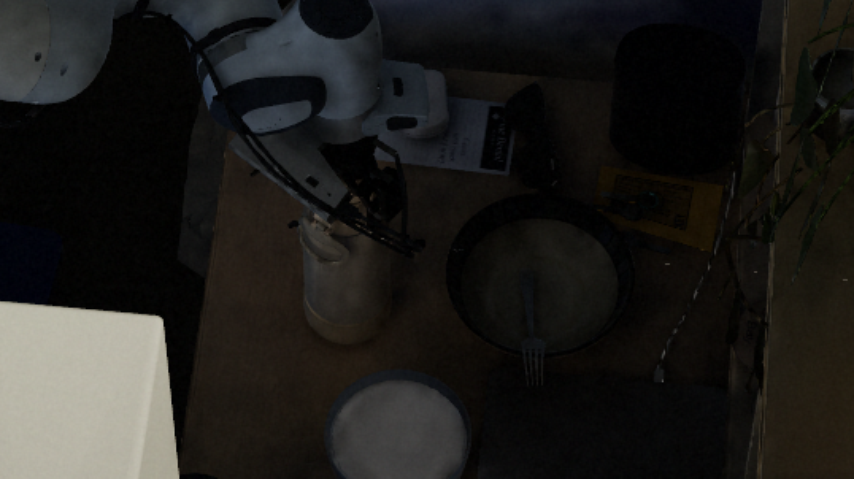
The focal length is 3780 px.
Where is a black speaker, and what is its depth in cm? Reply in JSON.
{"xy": [656, 68], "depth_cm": 403.8}
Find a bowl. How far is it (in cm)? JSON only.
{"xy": [600, 292], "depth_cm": 405.2}
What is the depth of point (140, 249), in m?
5.00
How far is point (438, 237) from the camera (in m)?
4.11
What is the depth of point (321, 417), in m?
4.00
